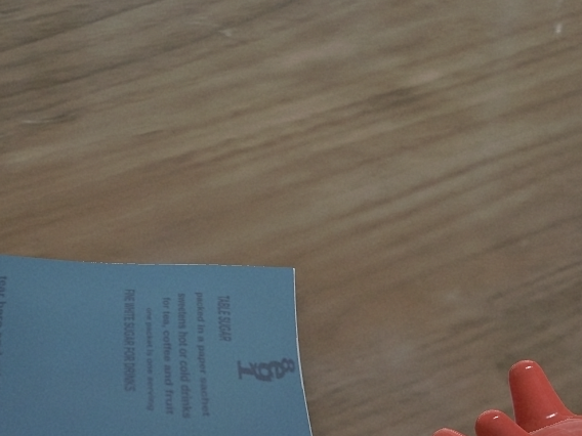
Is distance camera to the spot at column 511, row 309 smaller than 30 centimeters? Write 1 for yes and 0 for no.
0
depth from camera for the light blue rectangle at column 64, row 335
47.2 centimeters
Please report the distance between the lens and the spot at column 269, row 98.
56.4 centimeters
